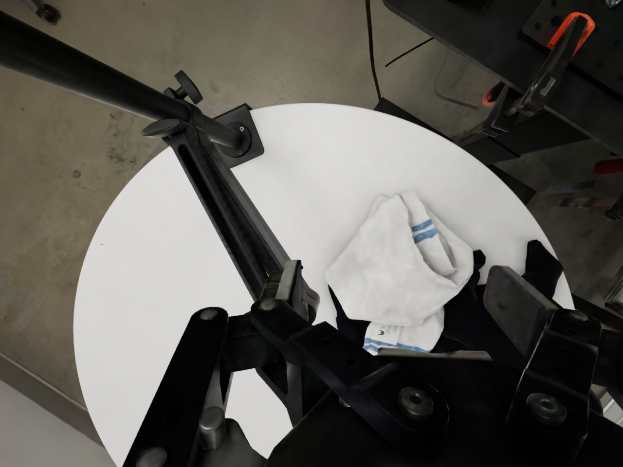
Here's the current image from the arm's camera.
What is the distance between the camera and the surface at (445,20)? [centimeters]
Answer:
37.3
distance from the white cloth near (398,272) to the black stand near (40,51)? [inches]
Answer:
16.9
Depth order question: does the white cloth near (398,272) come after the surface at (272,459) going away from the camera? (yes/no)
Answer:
Yes
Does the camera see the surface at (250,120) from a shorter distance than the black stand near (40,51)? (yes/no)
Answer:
No
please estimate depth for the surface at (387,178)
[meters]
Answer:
0.535
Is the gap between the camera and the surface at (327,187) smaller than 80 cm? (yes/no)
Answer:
Yes
